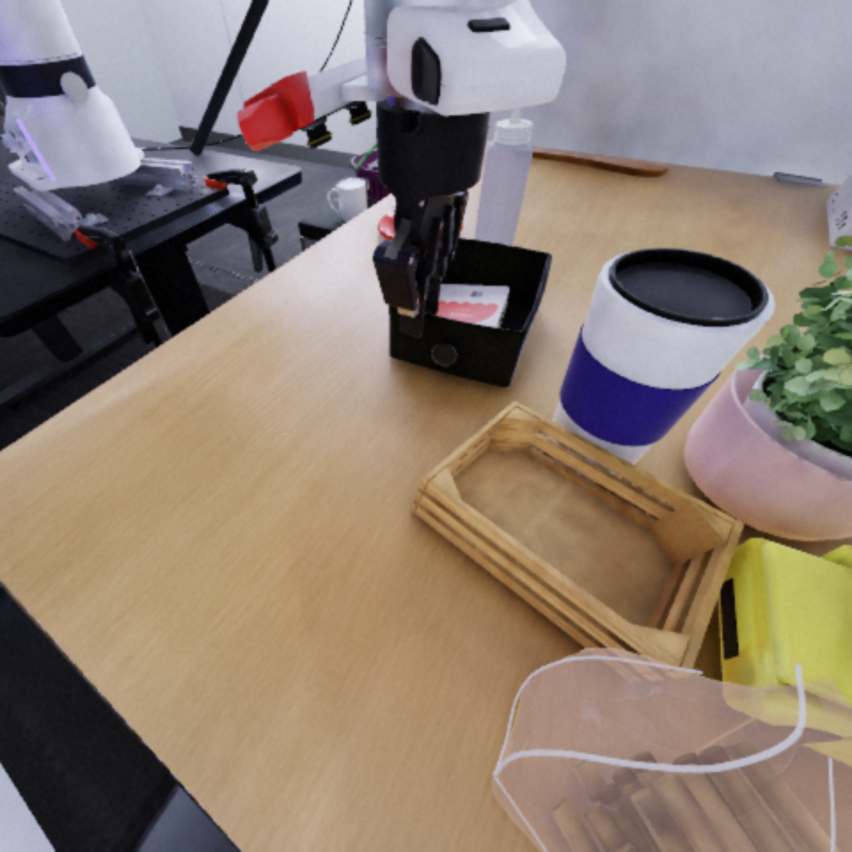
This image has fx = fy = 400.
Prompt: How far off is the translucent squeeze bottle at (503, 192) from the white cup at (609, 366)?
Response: 12.4 inches

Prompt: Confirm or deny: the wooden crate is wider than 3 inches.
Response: yes

